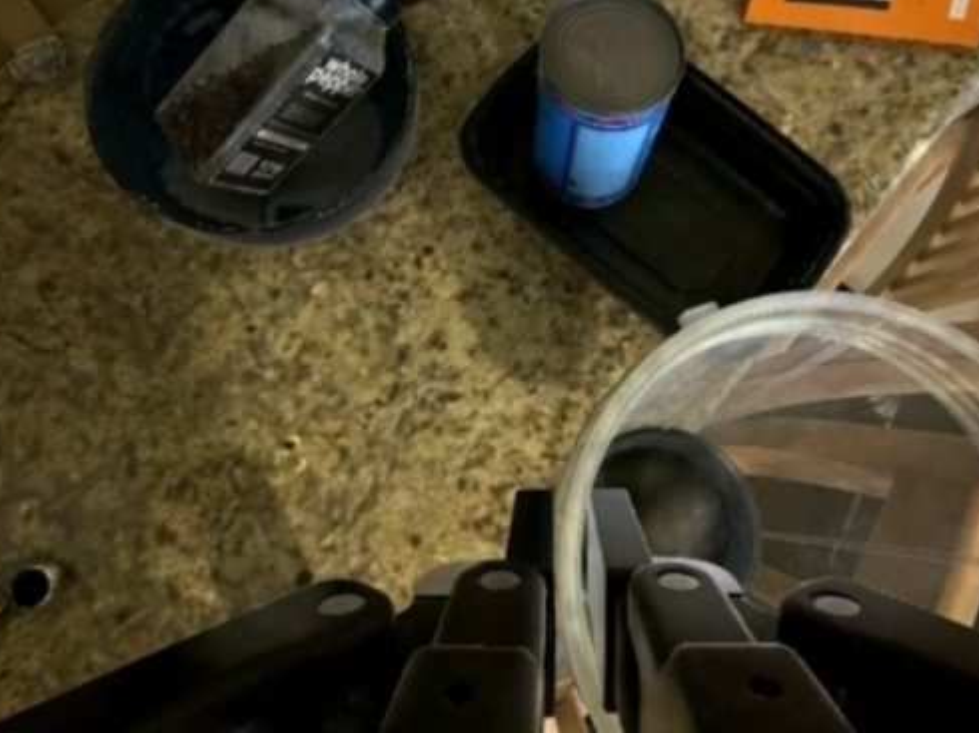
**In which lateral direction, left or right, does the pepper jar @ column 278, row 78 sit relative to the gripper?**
left

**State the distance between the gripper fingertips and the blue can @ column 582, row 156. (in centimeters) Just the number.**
26.8

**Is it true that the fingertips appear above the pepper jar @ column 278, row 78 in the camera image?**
no

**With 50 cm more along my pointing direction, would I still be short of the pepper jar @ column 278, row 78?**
no

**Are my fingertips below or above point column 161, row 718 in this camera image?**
above

